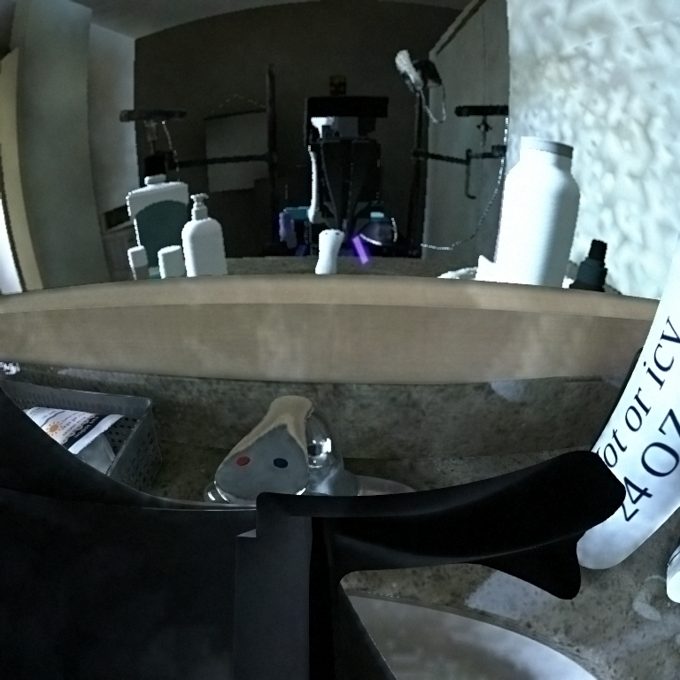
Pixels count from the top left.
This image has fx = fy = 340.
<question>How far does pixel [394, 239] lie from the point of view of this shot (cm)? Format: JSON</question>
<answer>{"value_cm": 18.5}</answer>
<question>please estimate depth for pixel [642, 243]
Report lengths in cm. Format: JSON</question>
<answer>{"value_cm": 16.7}</answer>
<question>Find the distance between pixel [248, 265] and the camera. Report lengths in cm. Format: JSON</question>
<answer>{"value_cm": 19.6}</answer>
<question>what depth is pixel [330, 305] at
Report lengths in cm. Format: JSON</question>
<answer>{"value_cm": 18.8}</answer>
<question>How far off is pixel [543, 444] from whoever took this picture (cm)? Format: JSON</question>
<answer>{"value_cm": 24.4}</answer>
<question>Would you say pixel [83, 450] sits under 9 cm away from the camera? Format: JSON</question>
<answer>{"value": false}</answer>
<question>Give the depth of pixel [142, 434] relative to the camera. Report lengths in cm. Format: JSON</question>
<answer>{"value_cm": 21.1}</answer>
